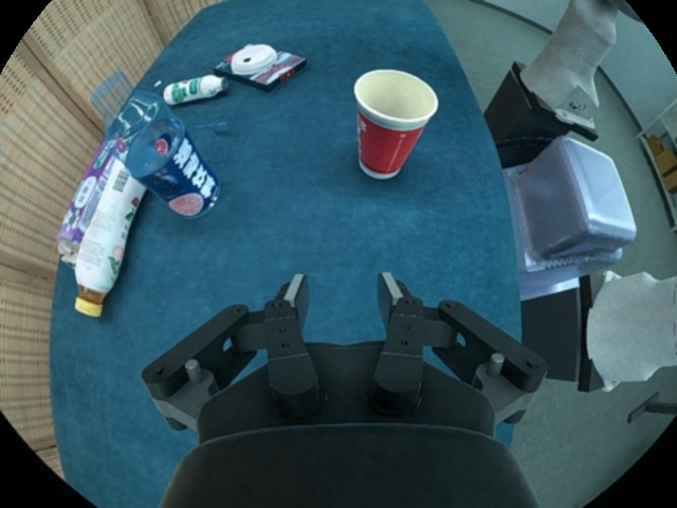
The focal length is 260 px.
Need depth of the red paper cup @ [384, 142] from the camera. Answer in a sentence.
The red paper cup @ [384, 142] is at a depth of 23.5 cm.

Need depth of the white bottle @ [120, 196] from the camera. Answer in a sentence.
The white bottle @ [120, 196] is at a depth of 24.8 cm.

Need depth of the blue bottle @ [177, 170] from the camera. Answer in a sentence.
The blue bottle @ [177, 170] is at a depth of 20.5 cm.

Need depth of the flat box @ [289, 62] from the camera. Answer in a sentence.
The flat box @ [289, 62] is at a depth of 36.0 cm.

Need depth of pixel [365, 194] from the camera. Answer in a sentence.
Pixel [365, 194] is at a depth of 30.5 cm.

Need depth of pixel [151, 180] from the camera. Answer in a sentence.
Pixel [151, 180] is at a depth of 19.2 cm.

